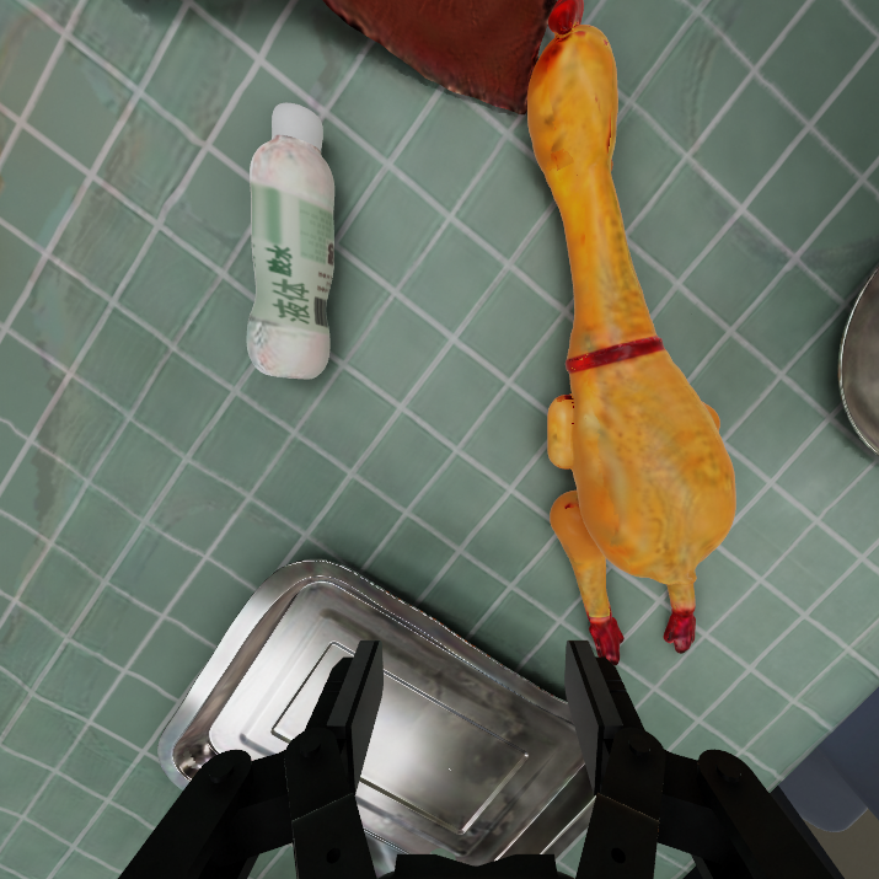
Please give the horizontal and the vertical move that line up the jaws with the surface at [499, 781]. Report lengths in cm.

right 1.8 cm, down 17.3 cm

Whether the white bottle at [306, 213] is to the gripper's right. Return a boolean.

false

If the gripper moves 4.7 cm in the direction it points, is it still short of the white bottle at [306, 213], or not? Return a boolean.

true

fingertips to the orange rubber chicken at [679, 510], full move in tool frame pls
Report lengths in cm.

right 8.6 cm, up 4.2 cm, forward 3.9 cm

